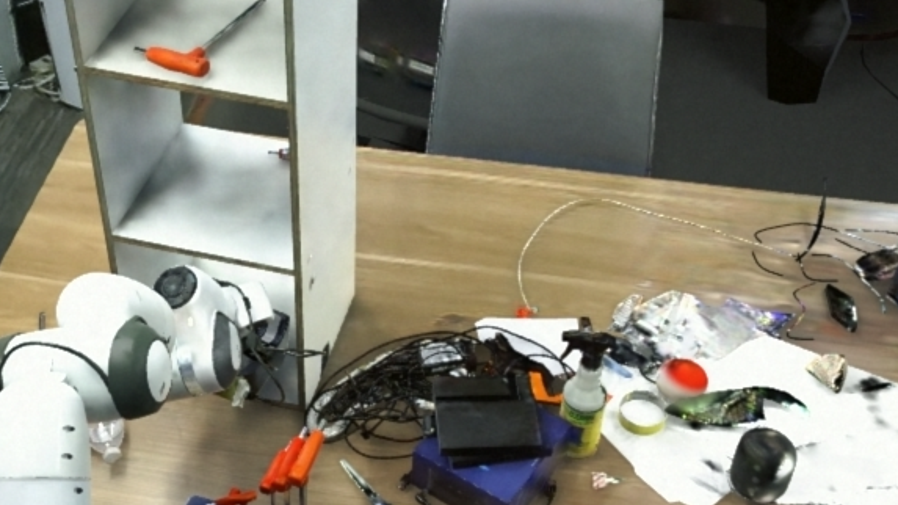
> Width of the flat black box seen at (481, 413) please.
about 0.5 feet
> How far away from the viewer does the flat black box seen at (481, 413) sit?
about 6.5 feet
